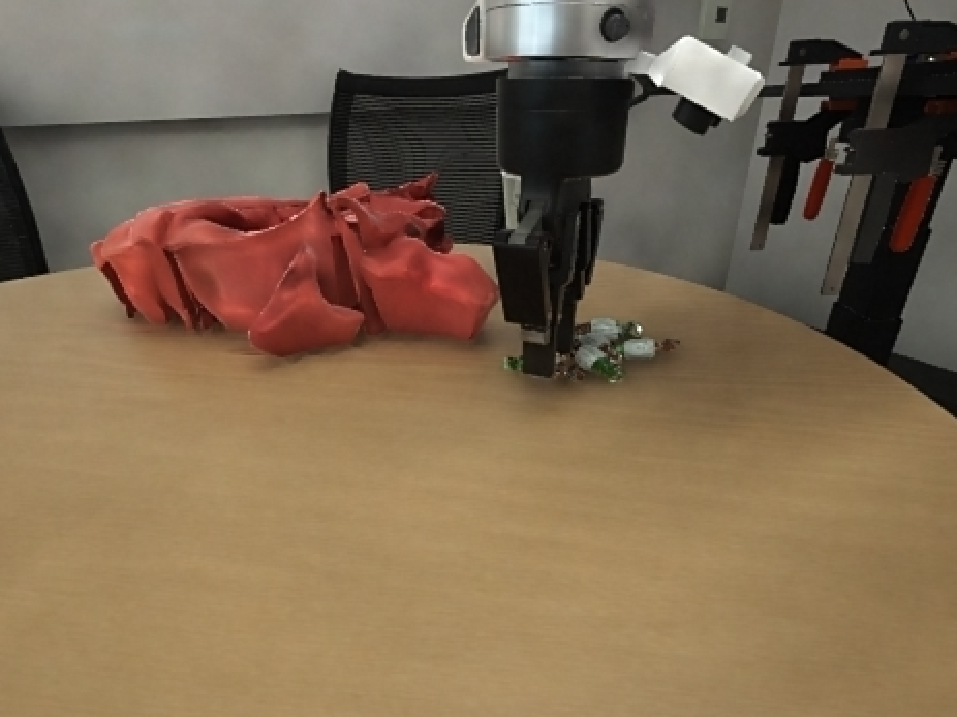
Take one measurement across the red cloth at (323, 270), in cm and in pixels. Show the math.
Actual span ≈ 29.9 cm
Edge pixels: (116, 293), (467, 255)
Apparent span = √((467 - 116)² + (293 - 255)²) = 353 px
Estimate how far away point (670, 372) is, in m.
0.402
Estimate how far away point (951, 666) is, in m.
0.196
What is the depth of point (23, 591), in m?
0.227
